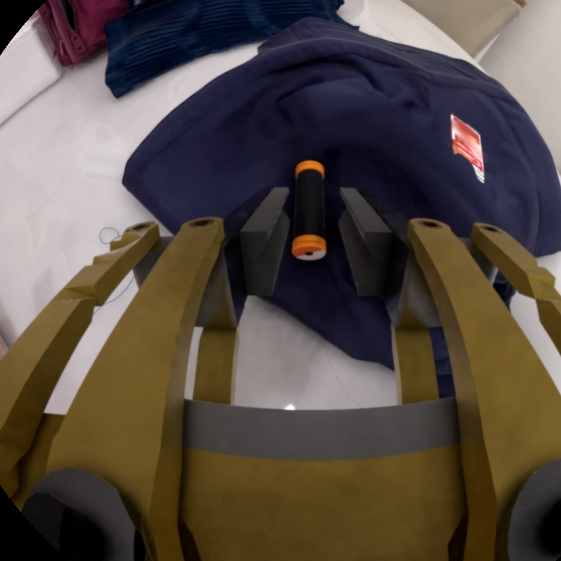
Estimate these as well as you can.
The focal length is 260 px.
[request] In terms of depth, which comes first from the camera: the red packet @ [463, 134] or point [441, 66]?
[reply] The red packet @ [463, 134].
[request] Which object, point [327, 56] or the dark blue ribbed towel @ [172, 21], has more distance to the camera?
[reply] The dark blue ribbed towel @ [172, 21].
[request] From the camera's point of view, which is nearer: point [187, 27] or point [407, 156]?
[reply] Point [407, 156].
